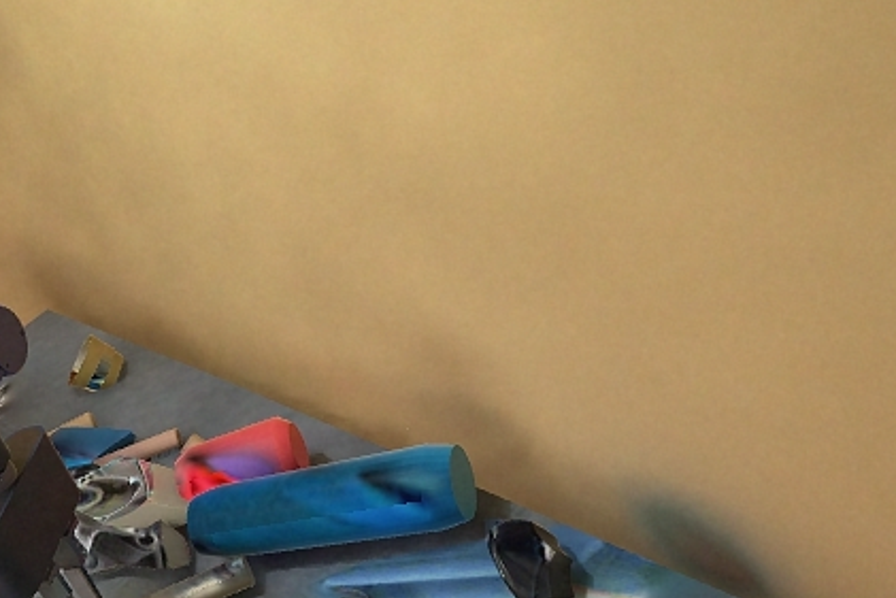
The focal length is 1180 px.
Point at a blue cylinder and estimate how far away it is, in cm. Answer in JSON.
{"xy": [437, 488], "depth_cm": 114.8}
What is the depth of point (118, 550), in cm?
135.8
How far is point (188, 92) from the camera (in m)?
1.25
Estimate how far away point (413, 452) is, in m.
1.18
